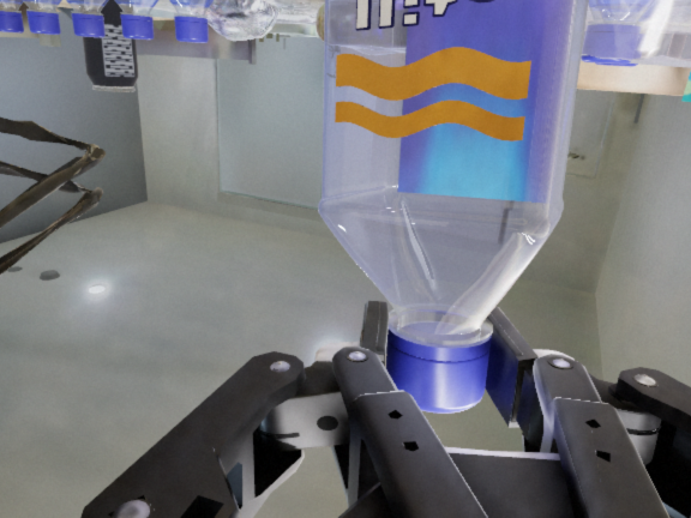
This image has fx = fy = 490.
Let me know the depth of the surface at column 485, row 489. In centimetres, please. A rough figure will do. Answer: It's about 9 centimetres away.
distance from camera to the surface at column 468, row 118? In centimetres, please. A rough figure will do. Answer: Depth: 11 centimetres.
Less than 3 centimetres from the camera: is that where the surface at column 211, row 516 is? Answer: no
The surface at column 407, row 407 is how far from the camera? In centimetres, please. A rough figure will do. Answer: Somewhere near 9 centimetres.
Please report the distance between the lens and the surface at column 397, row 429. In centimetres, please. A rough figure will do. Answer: About 9 centimetres from the camera.
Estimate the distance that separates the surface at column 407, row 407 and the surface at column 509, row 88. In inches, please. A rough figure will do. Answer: ~3 inches
